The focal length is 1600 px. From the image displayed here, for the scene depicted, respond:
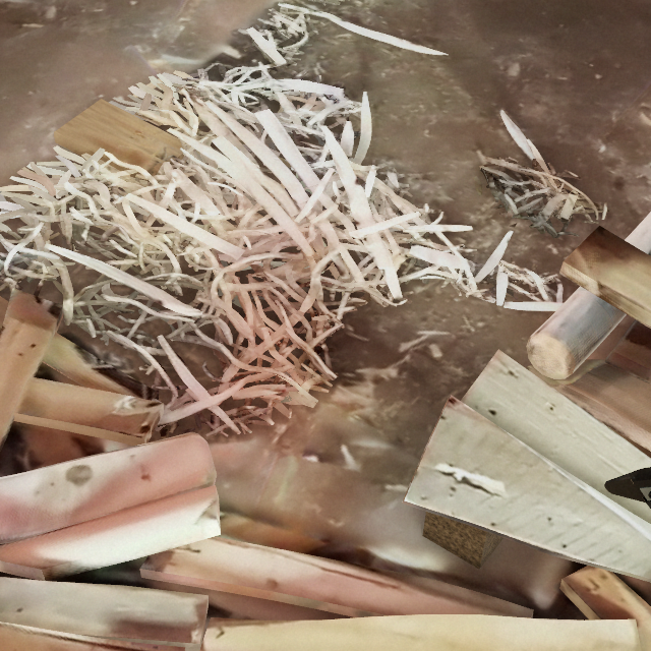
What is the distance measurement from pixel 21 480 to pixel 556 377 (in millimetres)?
413

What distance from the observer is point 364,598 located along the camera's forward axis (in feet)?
3.742

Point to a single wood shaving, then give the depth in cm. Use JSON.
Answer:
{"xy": [490, 267], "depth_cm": 138.7}

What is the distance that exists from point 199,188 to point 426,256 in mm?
212

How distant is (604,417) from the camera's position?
1.226 metres

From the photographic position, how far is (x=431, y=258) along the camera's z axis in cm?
138.5

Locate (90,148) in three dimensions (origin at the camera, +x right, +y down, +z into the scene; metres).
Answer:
(-0.214, -0.162, 1.454)

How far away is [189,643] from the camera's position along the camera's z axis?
111.2 cm

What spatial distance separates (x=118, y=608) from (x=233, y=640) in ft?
0.289

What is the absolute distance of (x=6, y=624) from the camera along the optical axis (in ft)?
3.609

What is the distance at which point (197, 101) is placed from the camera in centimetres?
149.0

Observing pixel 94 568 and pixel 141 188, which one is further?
pixel 141 188

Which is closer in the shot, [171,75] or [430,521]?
[430,521]

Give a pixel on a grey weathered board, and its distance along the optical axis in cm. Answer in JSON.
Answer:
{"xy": [459, 478], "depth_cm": 113.9}

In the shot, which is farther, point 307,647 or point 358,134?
point 358,134

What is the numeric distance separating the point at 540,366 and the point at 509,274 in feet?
0.555

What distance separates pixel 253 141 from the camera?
1.459 metres

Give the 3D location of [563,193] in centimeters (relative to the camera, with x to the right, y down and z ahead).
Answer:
(21.6, -12.0, 145.2)

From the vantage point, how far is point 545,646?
3.621ft
